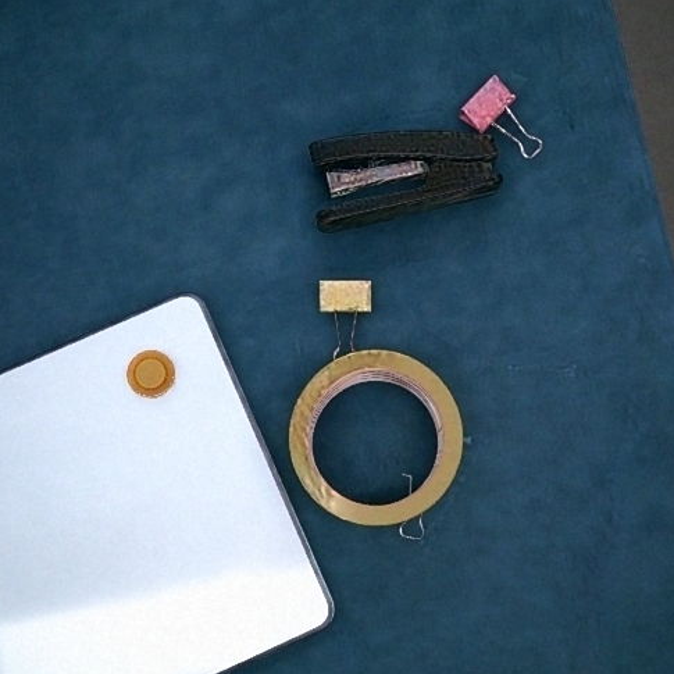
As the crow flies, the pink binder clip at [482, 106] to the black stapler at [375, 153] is 3.1 in.
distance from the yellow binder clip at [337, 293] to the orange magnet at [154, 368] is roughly 4.8 in
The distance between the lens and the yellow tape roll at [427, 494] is 21.3 in.
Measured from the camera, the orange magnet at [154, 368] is 23.5 in away.
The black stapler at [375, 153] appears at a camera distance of 23.6 in.
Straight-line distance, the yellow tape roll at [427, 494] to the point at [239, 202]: 8.8 in.
